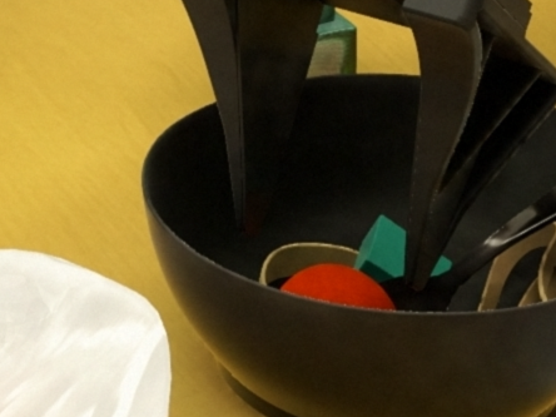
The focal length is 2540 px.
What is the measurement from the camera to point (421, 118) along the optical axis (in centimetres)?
75.7

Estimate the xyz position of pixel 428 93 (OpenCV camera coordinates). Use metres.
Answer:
(0.044, -0.034, 0.749)

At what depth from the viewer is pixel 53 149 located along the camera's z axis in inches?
39.35

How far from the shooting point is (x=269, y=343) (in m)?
0.789

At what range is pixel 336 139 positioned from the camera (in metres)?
0.920

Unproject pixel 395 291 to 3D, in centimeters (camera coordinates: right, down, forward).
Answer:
(4.0, 2.8, 86.8)

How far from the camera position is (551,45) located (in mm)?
1109

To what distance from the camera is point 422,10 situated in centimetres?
71.3

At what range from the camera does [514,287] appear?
0.897 m

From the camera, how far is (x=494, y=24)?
0.727 meters

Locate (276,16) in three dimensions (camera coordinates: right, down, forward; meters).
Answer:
(-0.001, -0.060, 0.798)

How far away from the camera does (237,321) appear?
2.600 ft
